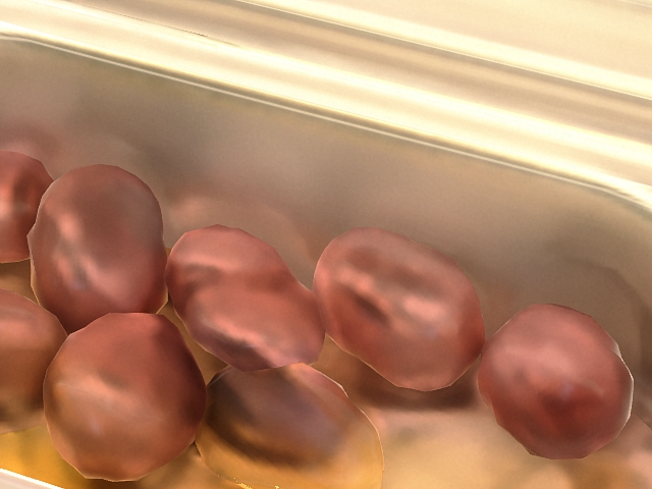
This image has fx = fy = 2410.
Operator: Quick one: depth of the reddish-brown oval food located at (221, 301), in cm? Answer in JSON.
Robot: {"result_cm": 67.2}
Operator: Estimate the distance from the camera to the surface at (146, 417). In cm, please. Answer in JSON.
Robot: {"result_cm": 65.8}
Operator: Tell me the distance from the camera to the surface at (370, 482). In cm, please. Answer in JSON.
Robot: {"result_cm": 66.2}
